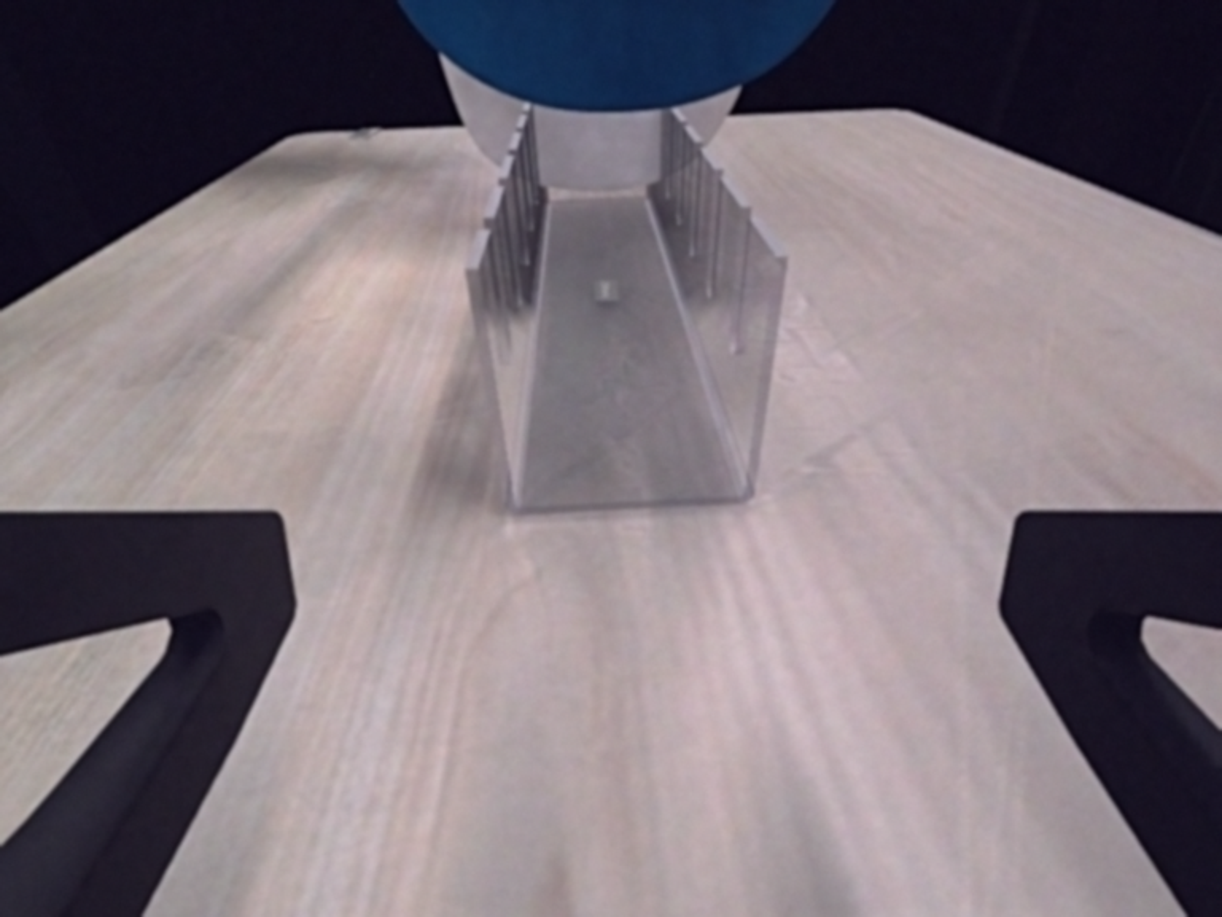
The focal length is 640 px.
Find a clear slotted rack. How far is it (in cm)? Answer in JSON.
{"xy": [597, 362], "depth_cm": 23.5}
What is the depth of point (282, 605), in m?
0.08
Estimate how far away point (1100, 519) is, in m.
0.07
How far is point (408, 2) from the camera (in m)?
0.18
